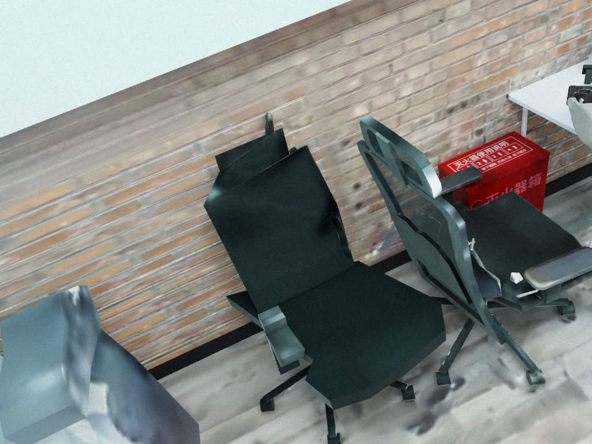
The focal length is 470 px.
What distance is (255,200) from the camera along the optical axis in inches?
70.34

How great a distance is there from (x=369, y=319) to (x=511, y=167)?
37.10 inches

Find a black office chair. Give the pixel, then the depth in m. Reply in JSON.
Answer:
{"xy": [548, 255], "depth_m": 1.772}

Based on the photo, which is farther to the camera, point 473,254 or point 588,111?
point 473,254

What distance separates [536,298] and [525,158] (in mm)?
709

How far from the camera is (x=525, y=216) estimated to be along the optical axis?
1950 millimetres

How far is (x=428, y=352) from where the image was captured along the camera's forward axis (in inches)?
67.14

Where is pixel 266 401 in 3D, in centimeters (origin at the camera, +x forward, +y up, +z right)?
(204.3, -78.5, -13.0)

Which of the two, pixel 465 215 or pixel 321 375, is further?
pixel 465 215

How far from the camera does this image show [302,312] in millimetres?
1902

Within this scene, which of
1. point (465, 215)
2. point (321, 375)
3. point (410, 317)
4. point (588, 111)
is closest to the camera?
point (588, 111)

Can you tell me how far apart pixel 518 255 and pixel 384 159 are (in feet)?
2.371

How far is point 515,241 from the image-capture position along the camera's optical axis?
1.866 meters

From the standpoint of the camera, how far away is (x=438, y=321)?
173.1 cm

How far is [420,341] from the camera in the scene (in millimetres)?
1684

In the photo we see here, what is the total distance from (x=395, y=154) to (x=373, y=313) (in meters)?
0.701

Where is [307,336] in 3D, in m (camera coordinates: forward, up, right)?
(1.803, -0.443, 0.046)

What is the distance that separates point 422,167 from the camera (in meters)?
1.283
